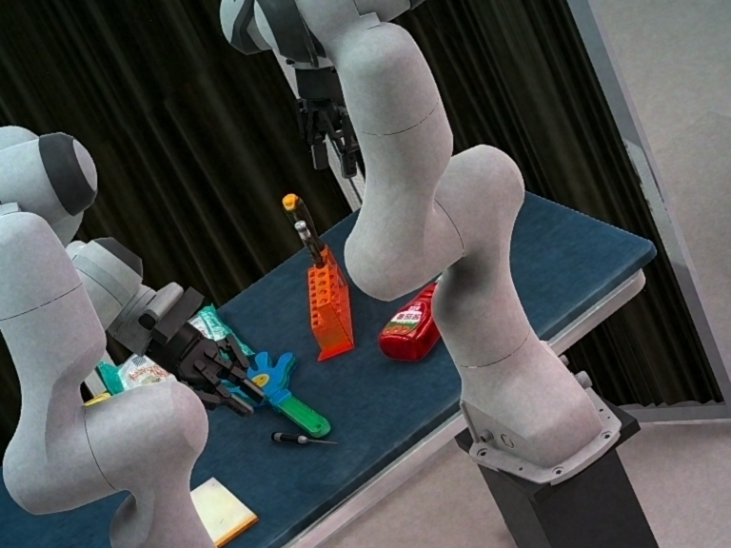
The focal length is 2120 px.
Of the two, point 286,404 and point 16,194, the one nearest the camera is point 16,194.
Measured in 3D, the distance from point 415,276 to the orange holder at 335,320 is 0.55 m.
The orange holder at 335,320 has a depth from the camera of 3.14 m.
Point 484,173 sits 2.63 m from the camera.
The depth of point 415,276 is 2.60 m.
